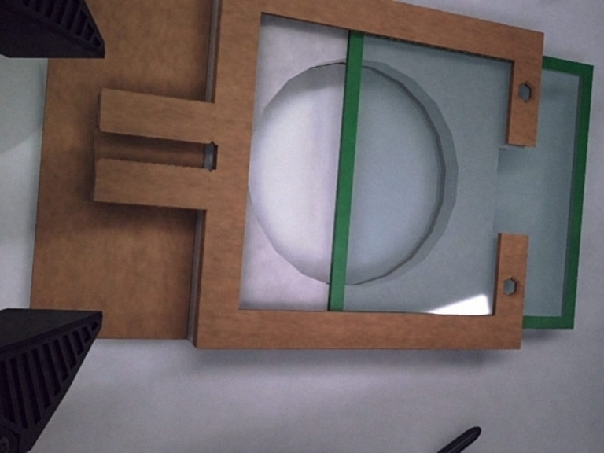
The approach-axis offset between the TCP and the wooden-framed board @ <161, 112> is 2 inches.
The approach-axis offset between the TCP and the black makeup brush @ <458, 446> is 6 inches.
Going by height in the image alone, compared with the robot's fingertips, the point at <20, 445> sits lower.
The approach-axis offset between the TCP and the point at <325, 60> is 4 inches.
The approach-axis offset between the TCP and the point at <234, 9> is 3 inches.
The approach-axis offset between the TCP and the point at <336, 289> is 4 inches.
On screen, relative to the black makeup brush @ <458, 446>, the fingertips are higher.
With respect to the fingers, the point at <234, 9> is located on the right.
